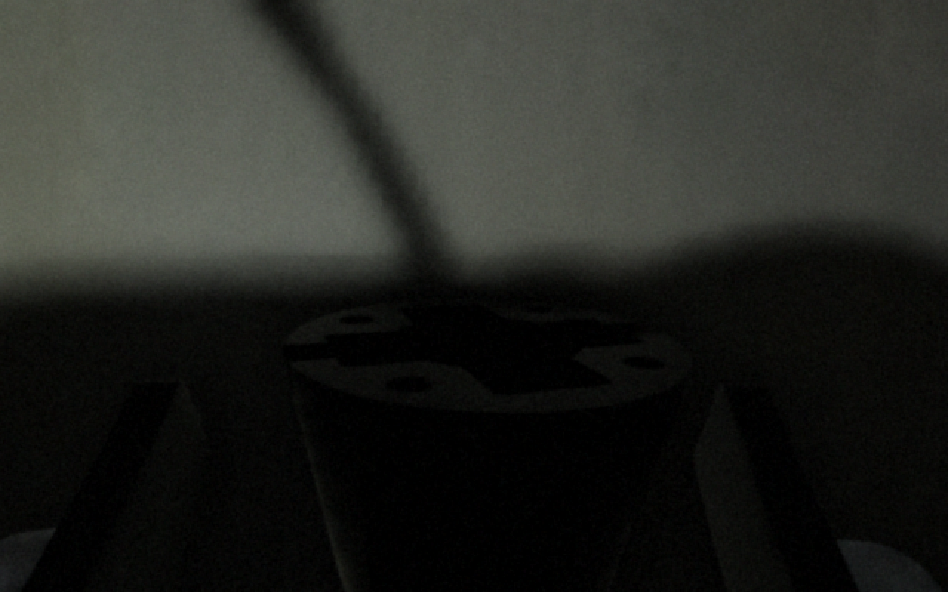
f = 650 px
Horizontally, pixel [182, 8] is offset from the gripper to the left.
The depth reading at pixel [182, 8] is 137 mm.
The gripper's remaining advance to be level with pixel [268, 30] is 56 mm.
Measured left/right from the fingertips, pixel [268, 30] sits 39 mm left.
